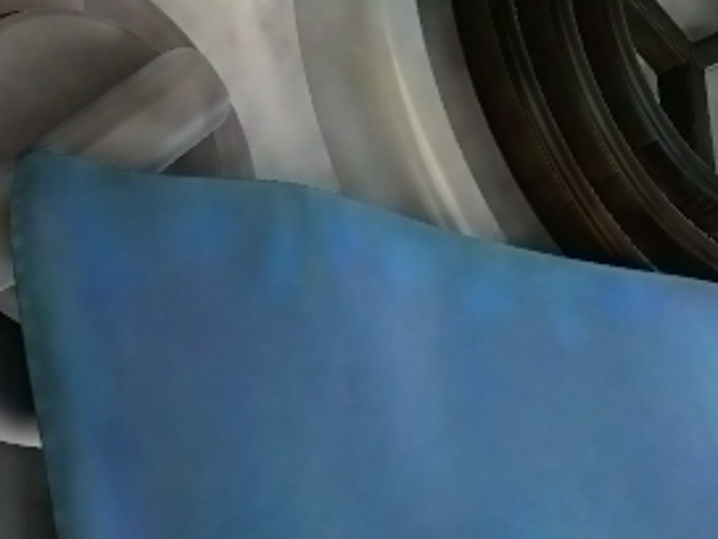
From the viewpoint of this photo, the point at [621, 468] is 16.5 centimeters away.
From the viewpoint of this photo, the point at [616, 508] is 16.3 centimeters away.
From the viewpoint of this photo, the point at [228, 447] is 12.6 centimeters away.
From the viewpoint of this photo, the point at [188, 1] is 16.8 centimeters away.
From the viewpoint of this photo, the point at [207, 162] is 15.0 centimeters away.
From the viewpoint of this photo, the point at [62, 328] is 11.9 centimeters away.
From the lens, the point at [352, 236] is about 14.8 centimeters away.
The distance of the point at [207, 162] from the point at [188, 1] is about 2.9 centimeters.
